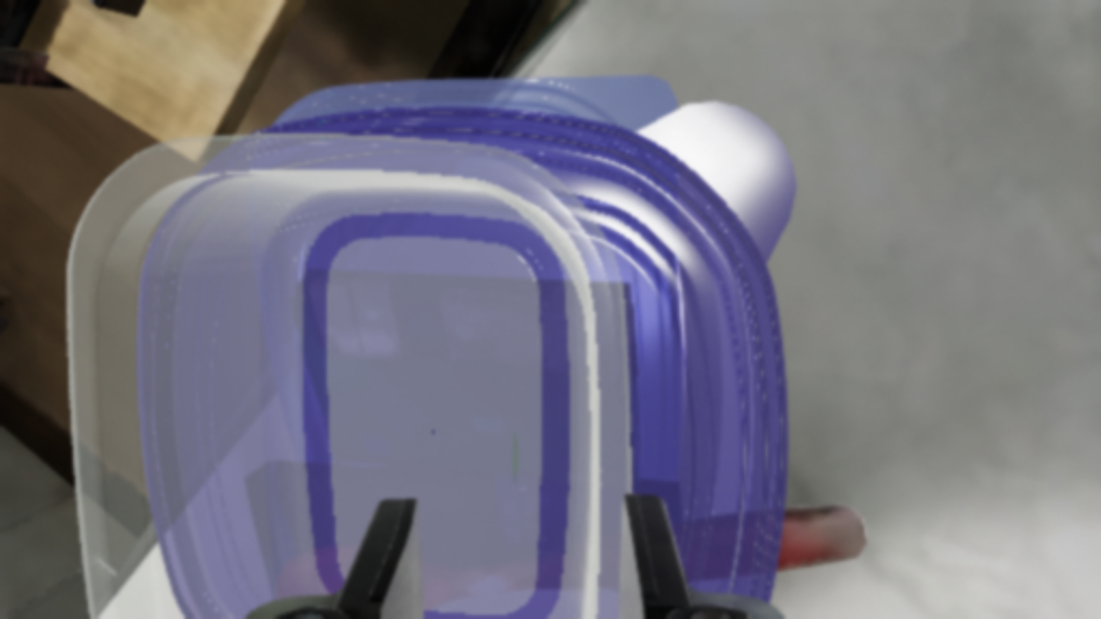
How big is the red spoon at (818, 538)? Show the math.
True size ≈ 2.0 cm
Edges: (782, 538), (866, 538)
Size in the image = 866 − 782 = 84 px
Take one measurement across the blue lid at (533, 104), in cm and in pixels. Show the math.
True size ≈ 9.9 cm
Edges: (292, 104), (677, 104)
Size in the image = 677 − 292 = 385 px
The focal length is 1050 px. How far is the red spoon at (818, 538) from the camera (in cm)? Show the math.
Depth = focal length × true size / size in the image = 1050 × 2.0 / 84 = 25.0 cm
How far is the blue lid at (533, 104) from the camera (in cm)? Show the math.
Depth = focal length × true size / size in the image = 1050 × 9.9 / 385 = 27.0 cm
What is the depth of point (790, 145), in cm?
30.9
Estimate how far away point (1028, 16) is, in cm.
29.5
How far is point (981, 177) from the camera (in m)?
0.302
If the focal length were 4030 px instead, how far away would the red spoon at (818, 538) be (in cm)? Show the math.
Depth = focal length × true size / size in the image = 4030 × 2.0 / 84 = 96.0 cm
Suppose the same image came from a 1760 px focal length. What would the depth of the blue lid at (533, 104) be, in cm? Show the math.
Depth = focal length × true size / size in the image = 1760 × 9.9 / 385 = 45.3 cm
